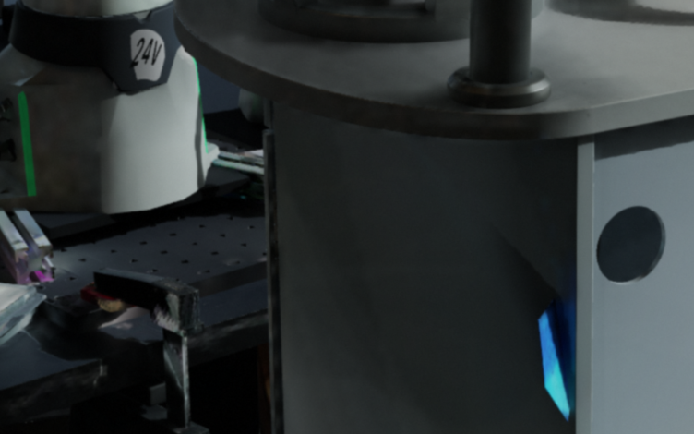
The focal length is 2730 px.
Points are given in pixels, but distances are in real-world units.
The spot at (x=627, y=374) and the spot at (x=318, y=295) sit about 232 mm from each other.
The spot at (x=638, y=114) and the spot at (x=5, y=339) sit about 770 mm from each other.
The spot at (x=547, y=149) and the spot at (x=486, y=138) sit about 40 mm from each other.
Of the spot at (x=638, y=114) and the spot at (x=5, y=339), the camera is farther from the spot at (x=5, y=339).
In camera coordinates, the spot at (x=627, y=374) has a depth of 1158 mm.
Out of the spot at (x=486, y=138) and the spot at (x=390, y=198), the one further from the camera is the spot at (x=390, y=198).
